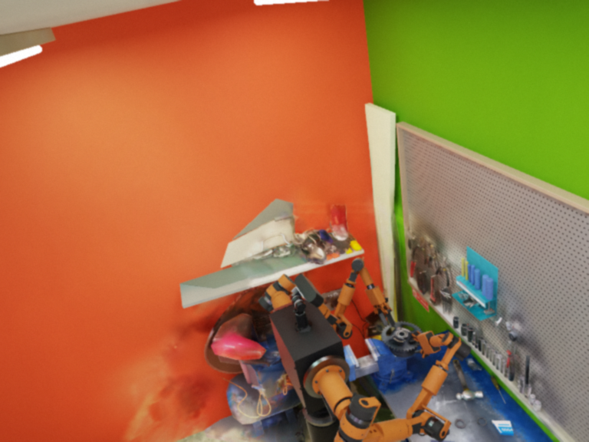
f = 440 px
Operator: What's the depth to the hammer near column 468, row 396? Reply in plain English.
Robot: From the viewpoint of this photo, the hammer near column 468, row 396 is 6.3 ft away.
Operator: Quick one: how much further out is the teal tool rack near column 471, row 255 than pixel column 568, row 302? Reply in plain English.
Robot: The teal tool rack near column 471, row 255 is more remote from the camera than pixel column 568, row 302 by 1.5 ft.
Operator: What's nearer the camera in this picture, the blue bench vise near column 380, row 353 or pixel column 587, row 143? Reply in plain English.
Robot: Of the blue bench vise near column 380, row 353 and pixel column 587, row 143, the shallower in depth is pixel column 587, row 143.
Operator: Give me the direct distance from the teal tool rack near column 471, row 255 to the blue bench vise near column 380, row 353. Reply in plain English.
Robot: The teal tool rack near column 471, row 255 and the blue bench vise near column 380, row 353 sit about 2.0 ft from each other.
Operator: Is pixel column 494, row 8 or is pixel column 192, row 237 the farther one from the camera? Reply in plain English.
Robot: Of pixel column 494, row 8 and pixel column 192, row 237, the one farther from the camera is pixel column 192, row 237.
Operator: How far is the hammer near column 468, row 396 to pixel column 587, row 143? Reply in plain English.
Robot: The 3D distance between the hammer near column 468, row 396 and pixel column 587, row 143 comes to 4.0 ft.
